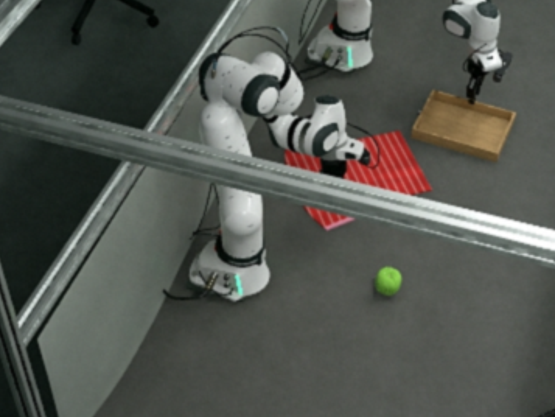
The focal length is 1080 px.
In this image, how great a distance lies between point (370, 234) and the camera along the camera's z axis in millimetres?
3187

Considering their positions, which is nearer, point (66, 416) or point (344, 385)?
point (66, 416)

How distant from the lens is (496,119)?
3526mm

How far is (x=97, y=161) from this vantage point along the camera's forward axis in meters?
4.480

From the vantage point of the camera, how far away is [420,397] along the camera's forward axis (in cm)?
279.3

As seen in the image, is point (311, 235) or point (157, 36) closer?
point (311, 235)

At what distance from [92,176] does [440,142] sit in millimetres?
1610

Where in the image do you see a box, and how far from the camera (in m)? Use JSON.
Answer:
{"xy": [442, 129], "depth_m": 3.491}

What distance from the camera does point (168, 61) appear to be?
492.5cm

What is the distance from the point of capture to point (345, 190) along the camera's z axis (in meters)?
1.646

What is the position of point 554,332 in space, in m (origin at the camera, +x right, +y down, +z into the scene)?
(0.755, 0.338, 2.932)

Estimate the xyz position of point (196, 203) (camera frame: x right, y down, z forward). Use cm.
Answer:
(-23.5, -1.6, 315.9)

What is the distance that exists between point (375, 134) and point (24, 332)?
1.523m

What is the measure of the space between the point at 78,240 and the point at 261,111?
0.522 m

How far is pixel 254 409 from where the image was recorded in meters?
2.775

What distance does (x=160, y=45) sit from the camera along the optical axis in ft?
16.416

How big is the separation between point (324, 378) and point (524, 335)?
567 mm

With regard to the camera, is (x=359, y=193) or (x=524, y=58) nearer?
(x=359, y=193)
